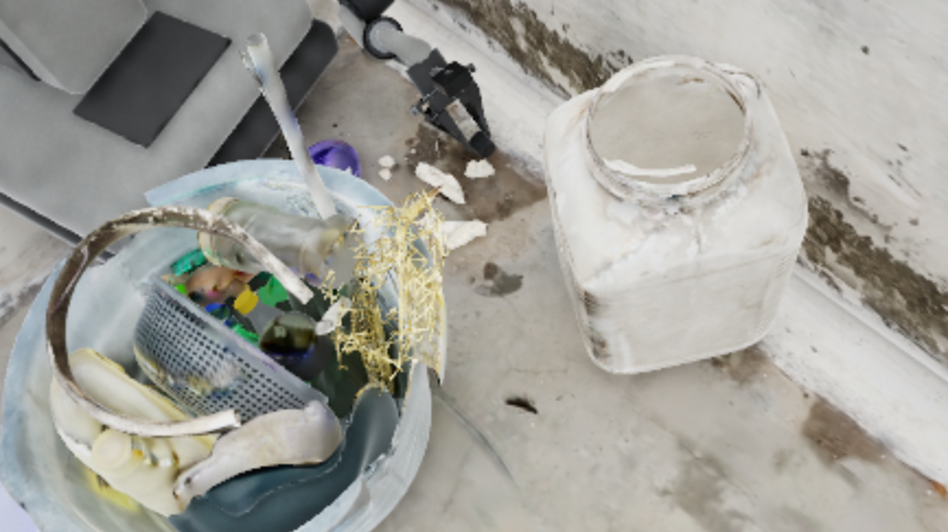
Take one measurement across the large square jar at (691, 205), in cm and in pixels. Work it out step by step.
True span ≈ 23.5 cm
Endpoints: (556, 239), (800, 178)
Span in pixels = √((800 − 556)² + (239 − 178)²) = 252 px
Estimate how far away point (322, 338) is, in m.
1.018
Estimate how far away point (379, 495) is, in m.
0.963
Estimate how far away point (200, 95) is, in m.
1.196
